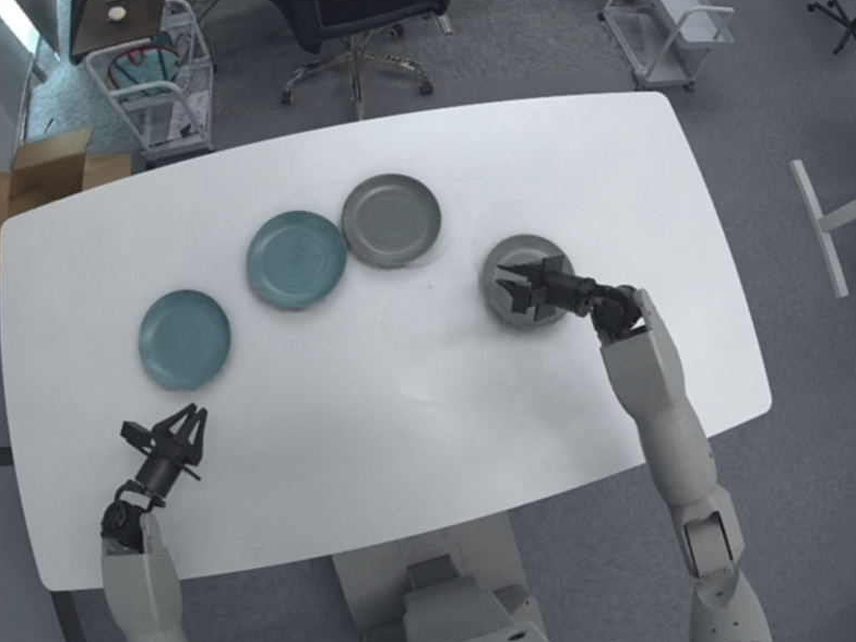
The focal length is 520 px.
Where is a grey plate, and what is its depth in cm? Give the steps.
Location: (407, 215)
Opposite edges: (343, 219), (441, 219)
Size in pixels = 441 - 343 = 98 px
Physical size ~ 18.1 cm
Depth = focal length * physical size / size in pixels = 520 * 18.1 / 98 = 96.0 cm
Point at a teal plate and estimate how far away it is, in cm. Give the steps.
Location: (296, 242)
Opposite edges: (247, 259), (347, 259)
Size in pixels = 347 - 247 = 100 px
Physical size ~ 18.5 cm
Depth = focal length * physical size / size in pixels = 520 * 18.5 / 100 = 96.2 cm
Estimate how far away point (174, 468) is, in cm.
69.7
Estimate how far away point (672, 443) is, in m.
0.691
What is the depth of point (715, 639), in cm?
49.5
